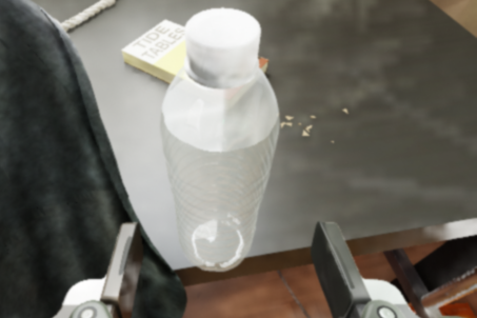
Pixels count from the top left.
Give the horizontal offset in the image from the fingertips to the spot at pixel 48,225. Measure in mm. left: 106 millimetres
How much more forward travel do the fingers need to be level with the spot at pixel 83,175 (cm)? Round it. 5 centimetres
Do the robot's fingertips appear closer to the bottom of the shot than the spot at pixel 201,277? no
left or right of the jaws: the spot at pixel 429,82 right
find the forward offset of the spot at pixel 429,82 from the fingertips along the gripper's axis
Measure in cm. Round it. 29 centimetres
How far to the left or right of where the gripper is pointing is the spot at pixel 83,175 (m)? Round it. left: 0.08 metres
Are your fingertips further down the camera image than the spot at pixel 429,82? yes
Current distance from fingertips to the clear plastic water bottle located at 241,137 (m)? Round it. 0.04 metres
